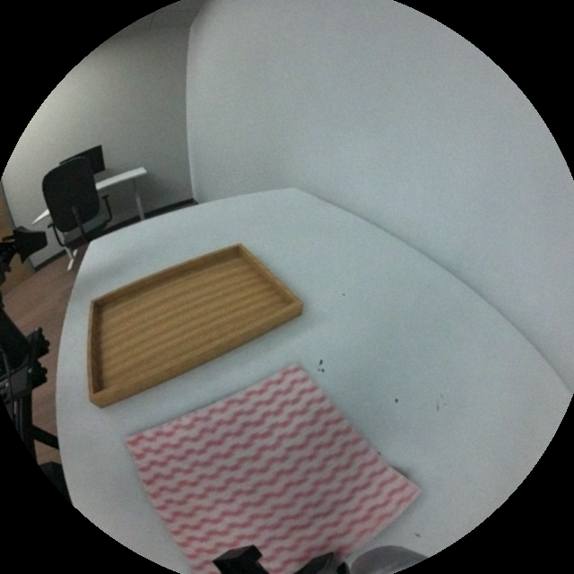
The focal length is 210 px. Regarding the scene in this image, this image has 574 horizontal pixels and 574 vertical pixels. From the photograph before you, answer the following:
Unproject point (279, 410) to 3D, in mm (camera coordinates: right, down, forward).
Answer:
(-8, 133, 200)

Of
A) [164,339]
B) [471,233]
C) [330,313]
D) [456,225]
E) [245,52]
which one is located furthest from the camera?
[245,52]

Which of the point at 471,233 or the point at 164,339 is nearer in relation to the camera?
the point at 164,339

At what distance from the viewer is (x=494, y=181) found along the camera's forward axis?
9.85 inches

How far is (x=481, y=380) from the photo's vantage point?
0.210m

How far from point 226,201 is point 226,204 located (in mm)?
31

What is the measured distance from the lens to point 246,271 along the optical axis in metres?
0.370

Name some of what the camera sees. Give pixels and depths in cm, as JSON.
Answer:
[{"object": "wooden tray", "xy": [186, 359], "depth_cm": 21.4}, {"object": "pink striped towel", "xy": [246, 480], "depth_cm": 13.8}]

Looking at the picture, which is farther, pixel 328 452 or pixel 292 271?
pixel 292 271

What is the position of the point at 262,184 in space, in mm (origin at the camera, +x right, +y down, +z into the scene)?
(-134, -559, 1051)

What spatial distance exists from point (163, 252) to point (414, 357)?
0.530 m

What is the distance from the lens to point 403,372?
0.237 meters

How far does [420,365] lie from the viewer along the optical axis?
244 mm

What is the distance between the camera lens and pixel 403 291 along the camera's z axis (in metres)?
0.363

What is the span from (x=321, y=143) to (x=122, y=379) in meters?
0.829

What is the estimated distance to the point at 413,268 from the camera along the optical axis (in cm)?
42.7

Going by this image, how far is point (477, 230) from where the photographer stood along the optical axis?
0.332m

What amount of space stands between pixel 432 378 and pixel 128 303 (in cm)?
49.0
